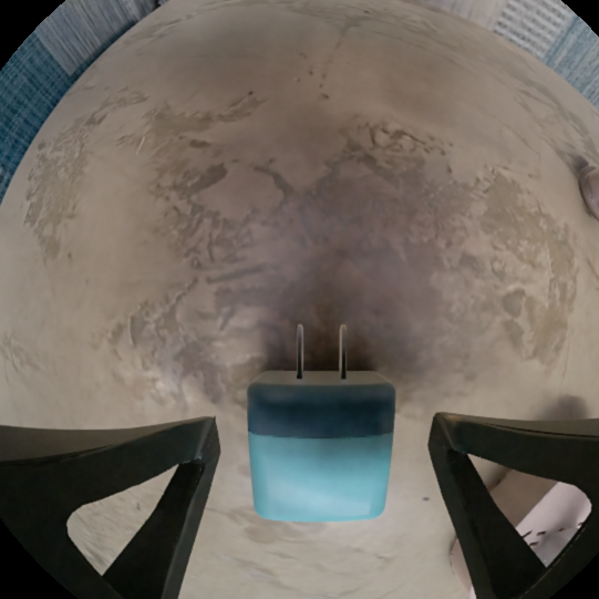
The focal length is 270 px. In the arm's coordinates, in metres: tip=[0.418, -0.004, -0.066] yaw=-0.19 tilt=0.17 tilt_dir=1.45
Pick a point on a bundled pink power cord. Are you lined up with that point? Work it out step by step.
Bundled pink power cord: pixel (591, 181)
Where the gripper would land: (324, 424)
Offset right in the image ≈ 0.165 m
Offset up in the image ≈ 0.113 m
Image right, in the arm's axes = (cos(yaw), sin(yaw)) = (cos(-0.19), sin(-0.19)) = (0.982, -0.189)
Image up, in the arm's axes = (-sin(yaw), cos(yaw)) = (0.189, 0.982)
Move = offset right × image right + offset up × image up = 0.165 × (0.982, -0.189) + 0.113 × (0.189, 0.982) = (0.183, 0.080) m
New position = tip + move = (0.418, -0.004) + (0.183, 0.080) = (0.601, 0.076) m
Length of the move = √(0.183² + 0.080²) = 0.200 m
Lined up (within 0.02 m)? 0.200 ≥ 0.02, so no
